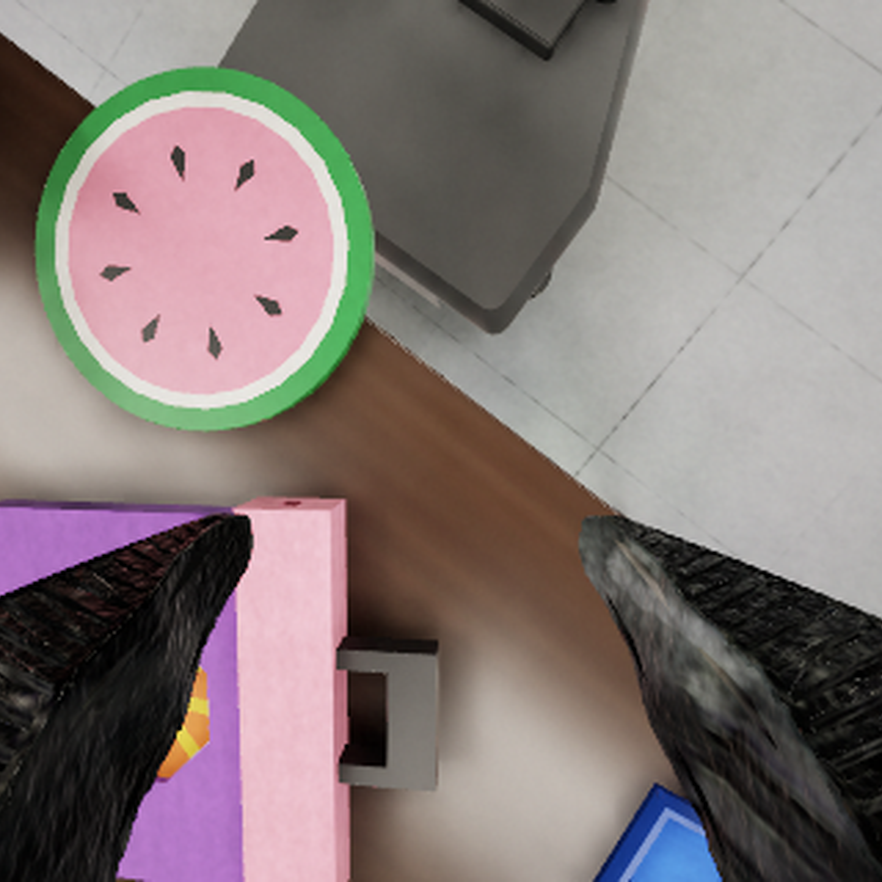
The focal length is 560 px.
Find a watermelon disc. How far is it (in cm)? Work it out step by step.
Position in the image: (166, 285)
Opposite edges: (205, 66), (205, 429)
Size in the image = 429 − 66 = 363 px
Actual size ≈ 13.1 cm
Depth = focal length × actual size / size in the image = 560 × 13.1 / 363 = 20.2 cm
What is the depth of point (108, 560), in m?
0.078
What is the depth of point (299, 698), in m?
0.203
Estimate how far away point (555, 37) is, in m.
0.723
